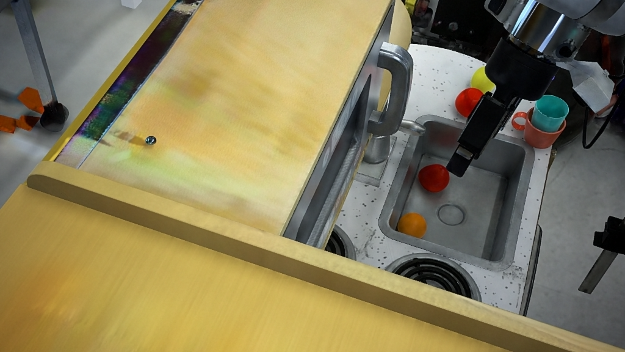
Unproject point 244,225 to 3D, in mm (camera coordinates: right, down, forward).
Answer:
(-40, 29, 427)

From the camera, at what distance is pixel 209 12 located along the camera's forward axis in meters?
0.612

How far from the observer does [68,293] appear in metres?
0.414

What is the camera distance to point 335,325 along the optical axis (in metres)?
0.411

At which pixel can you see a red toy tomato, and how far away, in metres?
[438,173], 1.109 metres

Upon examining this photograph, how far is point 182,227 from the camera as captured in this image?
17.01 inches

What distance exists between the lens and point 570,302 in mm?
1593

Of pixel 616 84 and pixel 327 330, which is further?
pixel 616 84

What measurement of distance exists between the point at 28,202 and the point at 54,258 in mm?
47

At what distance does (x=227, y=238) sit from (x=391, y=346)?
0.111 meters

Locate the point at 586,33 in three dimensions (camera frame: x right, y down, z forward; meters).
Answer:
(0.298, -0.154, 0.796)

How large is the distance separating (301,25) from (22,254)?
295 mm

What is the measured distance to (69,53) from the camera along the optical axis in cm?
201.8

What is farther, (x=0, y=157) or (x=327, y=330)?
(x=0, y=157)

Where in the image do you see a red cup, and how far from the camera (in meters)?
(538,140), 1.094 meters

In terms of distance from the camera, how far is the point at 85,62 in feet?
6.554

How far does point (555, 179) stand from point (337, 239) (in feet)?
3.385

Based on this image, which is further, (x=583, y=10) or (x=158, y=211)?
(x=583, y=10)

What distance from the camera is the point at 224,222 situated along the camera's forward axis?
0.428 meters
